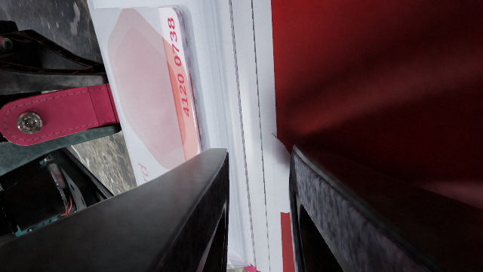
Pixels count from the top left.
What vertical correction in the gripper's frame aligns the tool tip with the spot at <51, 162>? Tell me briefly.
You'd move 6 inches down.

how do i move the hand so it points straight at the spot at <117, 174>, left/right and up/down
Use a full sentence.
Depth aside, aligning with the spot at <117, 174> needs a move of 4 inches left and 4 inches down.

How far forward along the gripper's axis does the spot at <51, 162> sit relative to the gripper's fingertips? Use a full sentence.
The approach depth from the fingertips to the spot at <51, 162> is about 10 inches.

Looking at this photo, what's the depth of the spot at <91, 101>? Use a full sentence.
The spot at <91, 101> appears at a camera distance of 6 inches.

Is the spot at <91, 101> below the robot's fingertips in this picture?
No.

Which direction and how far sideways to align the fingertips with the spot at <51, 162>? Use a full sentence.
In the left-right direction, the spot at <51, 162> is displaced from the claw by 9 inches left.

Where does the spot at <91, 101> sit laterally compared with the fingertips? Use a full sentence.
The left/right gap between the gripper fingers and the spot at <91, 101> measures 3 inches left.

